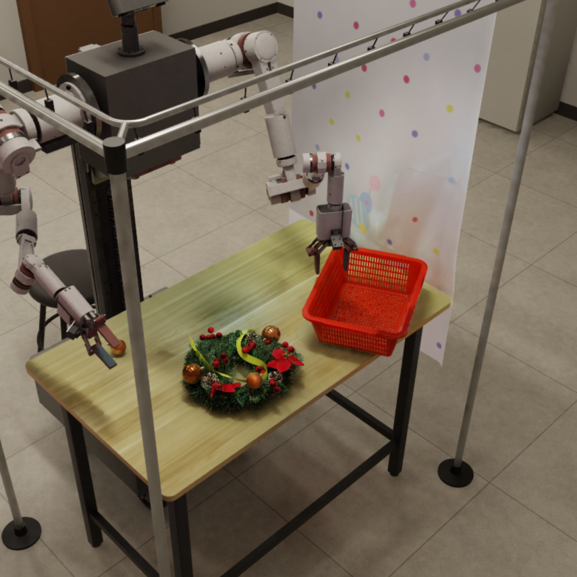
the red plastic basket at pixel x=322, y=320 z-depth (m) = 2.14
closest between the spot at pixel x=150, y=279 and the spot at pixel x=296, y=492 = spot at pixel x=296, y=492
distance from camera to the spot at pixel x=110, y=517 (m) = 2.67
